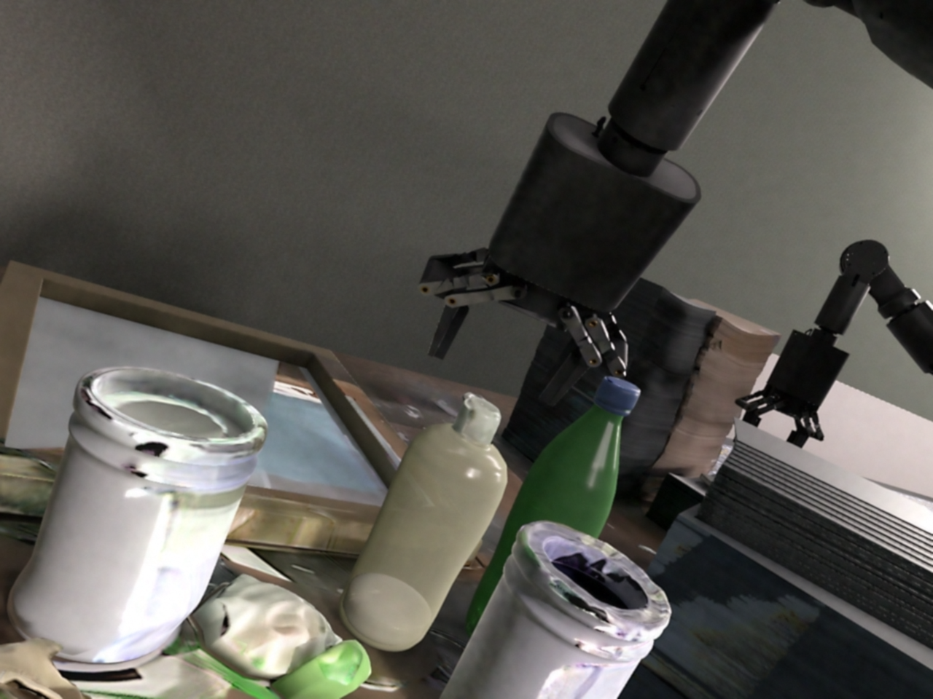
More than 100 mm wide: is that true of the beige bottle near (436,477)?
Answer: No
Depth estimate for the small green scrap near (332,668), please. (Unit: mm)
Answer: 447
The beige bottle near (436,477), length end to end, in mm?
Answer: 179
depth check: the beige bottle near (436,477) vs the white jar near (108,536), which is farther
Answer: beige bottle
